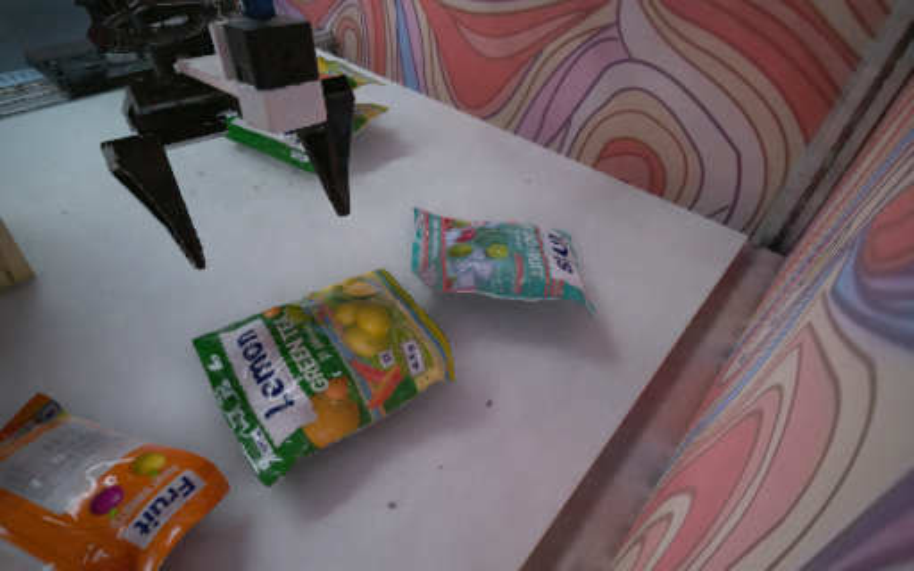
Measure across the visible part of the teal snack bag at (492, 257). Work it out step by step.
Physical size: about 14.8 cm
Opposite edges: (412, 244), (580, 272)
Size in the image = sqrt((580 - 412)^2 + (272 - 244)^2) = 170 px
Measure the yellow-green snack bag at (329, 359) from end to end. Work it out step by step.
Physical size: about 14.7 cm
Opposite edges: (225, 416), (423, 308)
Size in the image = sqrt((423 - 225)^2 + (416 - 308)^2) = 226 px
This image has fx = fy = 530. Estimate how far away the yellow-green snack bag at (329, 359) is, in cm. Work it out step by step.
Distance = focal length * physical size / size in the image = 530 * 14.7 / 226 = 34.5 cm
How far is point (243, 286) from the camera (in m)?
0.43
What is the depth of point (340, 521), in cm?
29.8
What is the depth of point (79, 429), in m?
0.29
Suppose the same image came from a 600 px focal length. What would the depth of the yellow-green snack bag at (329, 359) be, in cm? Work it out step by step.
Distance = focal length * physical size / size in the image = 600 * 14.7 / 226 = 39.0 cm
